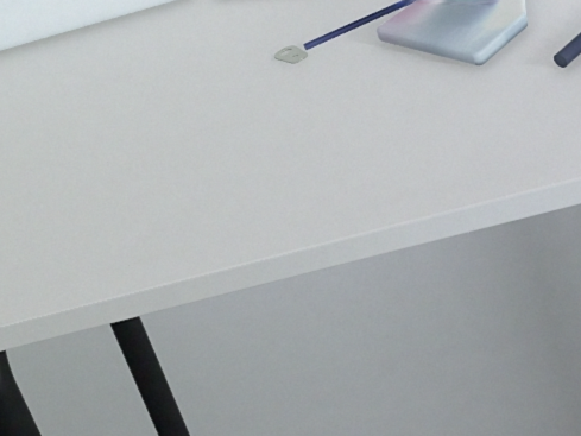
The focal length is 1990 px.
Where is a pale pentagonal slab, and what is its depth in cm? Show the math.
Location: (477, 1)
Edges: (385, 42), (526, 6)
Apparent span = sqrt((526 - 385)^2 + (42 - 6)^2) = 146 px
True span: about 8.9 cm
Distance = focal length * true span / apparent span = 1990 * 8.9 / 146 = 121.3 cm
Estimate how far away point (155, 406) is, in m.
1.477
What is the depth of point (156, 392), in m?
1.471
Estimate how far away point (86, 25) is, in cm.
134.7
